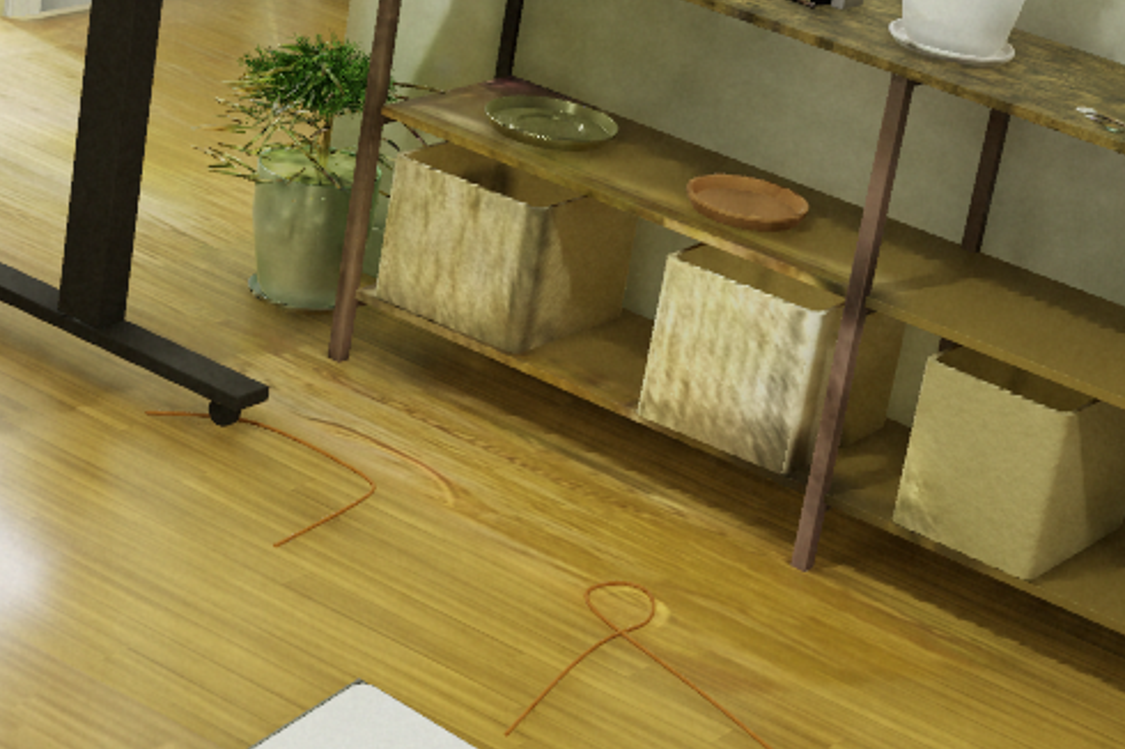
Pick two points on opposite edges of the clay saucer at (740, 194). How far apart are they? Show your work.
Actual span ≈ 17.7 cm
Edges: (686, 193), (808, 213)
Span in pixels = √((808 - 686)² + (213 - 193)²) = 124 px
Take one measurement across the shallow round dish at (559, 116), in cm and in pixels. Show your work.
Actual span ≈ 20.3 cm
Edges: (484, 112), (617, 134)
Span in pixels = √((617 - 484)² + (134 - 112)²) = 135 px
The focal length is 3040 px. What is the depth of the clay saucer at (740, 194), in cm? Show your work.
Distance from the camera = focal length × actual span / span in pixels = 3040 × 17.7 / 124 = 433.9 cm
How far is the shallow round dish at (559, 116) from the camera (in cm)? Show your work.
Distance from the camera = focal length × actual span / span in pixels = 3040 × 20.3 / 135 = 457.1 cm
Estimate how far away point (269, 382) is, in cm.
459.4
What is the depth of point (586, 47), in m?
4.745
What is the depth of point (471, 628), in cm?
396.2
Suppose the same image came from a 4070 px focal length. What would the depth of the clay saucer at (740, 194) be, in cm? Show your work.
Distance from the camera = focal length × actual span / span in pixels = 4070 × 17.7 / 124 = 581.0 cm
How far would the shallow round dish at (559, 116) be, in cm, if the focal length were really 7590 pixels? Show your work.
Distance from the camera = focal length × actual span / span in pixels = 7590 × 20.3 / 135 = 1141.3 cm
